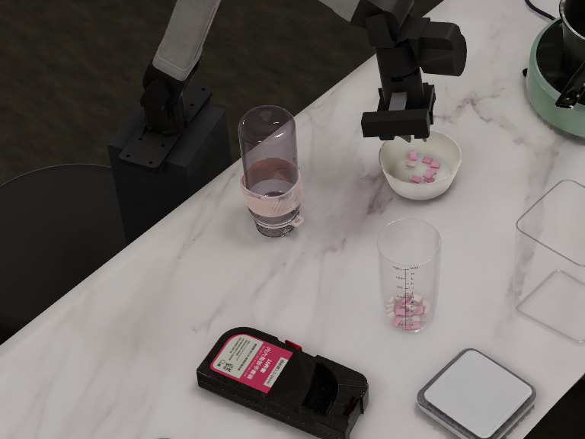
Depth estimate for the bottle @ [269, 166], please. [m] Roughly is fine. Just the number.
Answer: 2.1
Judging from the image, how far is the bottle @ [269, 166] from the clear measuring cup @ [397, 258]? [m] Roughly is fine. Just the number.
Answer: 0.2
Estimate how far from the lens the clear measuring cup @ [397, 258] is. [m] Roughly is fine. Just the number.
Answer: 2.0
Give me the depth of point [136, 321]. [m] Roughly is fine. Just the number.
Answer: 2.1
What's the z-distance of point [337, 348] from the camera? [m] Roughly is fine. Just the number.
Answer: 2.0
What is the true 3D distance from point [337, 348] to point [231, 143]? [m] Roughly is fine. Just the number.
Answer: 1.4
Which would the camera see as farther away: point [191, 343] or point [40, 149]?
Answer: point [40, 149]
